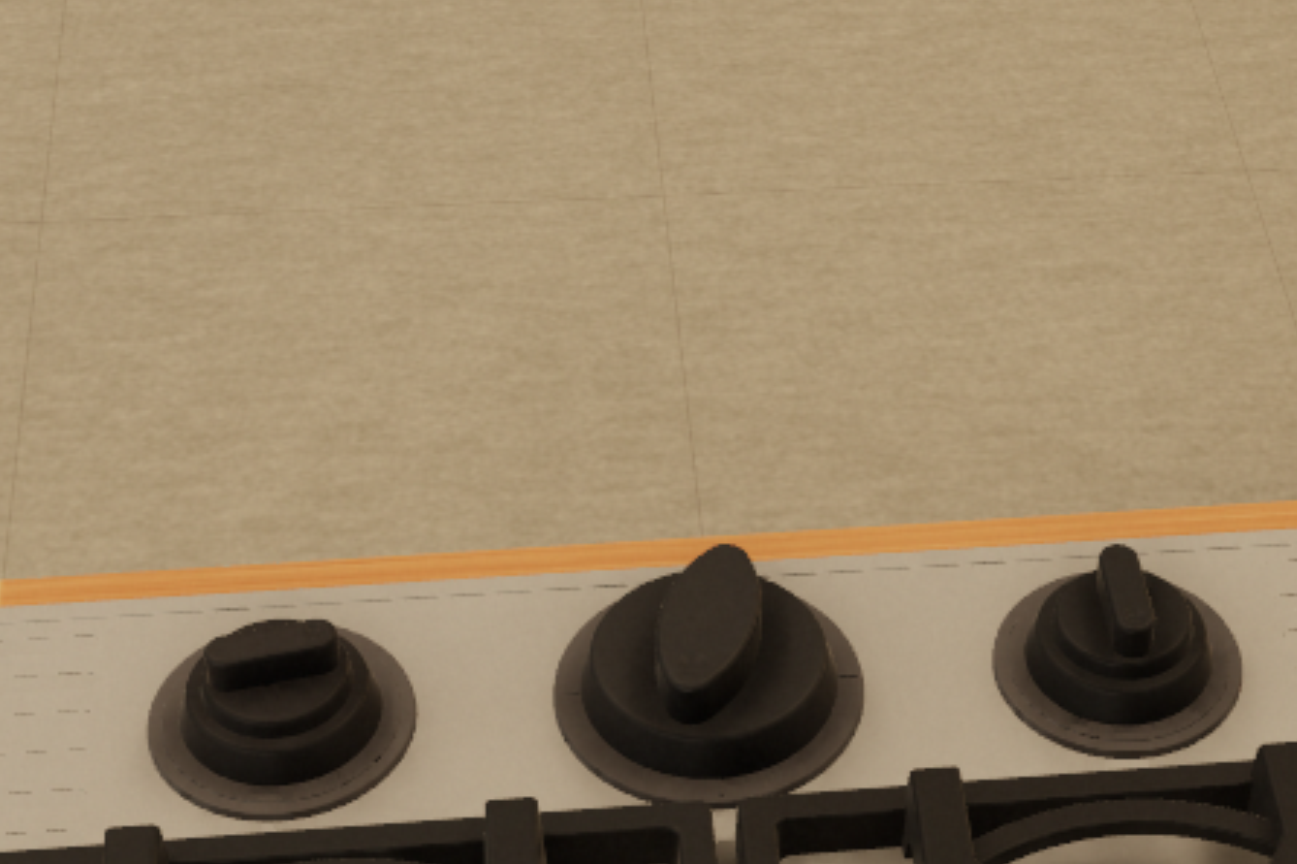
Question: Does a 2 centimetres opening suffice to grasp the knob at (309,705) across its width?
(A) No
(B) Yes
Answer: A

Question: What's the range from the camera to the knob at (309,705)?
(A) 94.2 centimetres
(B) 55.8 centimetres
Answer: B

